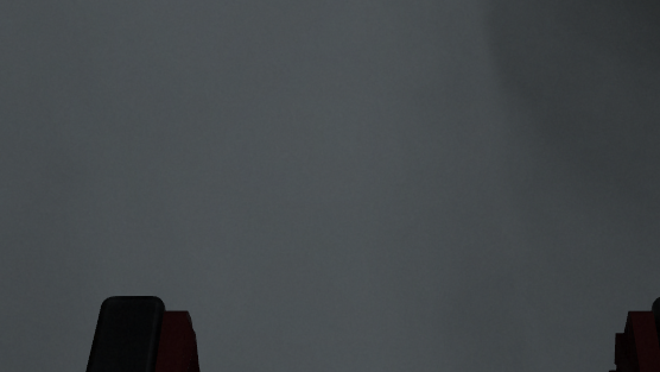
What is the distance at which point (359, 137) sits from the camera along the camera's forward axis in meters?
0.30

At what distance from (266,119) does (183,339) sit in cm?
18.5

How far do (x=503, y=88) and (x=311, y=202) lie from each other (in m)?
0.05

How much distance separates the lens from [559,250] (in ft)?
0.95

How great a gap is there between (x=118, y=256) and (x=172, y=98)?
0.120 feet

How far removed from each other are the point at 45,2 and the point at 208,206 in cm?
6.0

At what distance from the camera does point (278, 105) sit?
299mm

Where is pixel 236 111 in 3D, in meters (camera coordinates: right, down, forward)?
(-0.020, -0.016, 0.299)

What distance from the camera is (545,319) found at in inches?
11.27

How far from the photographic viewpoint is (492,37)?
301 mm

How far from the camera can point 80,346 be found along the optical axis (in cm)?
28.9

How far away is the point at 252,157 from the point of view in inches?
11.69

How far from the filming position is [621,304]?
0.939 ft

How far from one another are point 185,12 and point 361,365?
88 mm

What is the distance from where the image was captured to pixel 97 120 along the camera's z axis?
0.30 meters

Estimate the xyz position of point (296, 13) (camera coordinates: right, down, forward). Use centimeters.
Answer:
(-0.8, -3.8, 30.4)

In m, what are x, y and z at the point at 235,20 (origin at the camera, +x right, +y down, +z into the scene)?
(-0.021, -0.037, 0.304)
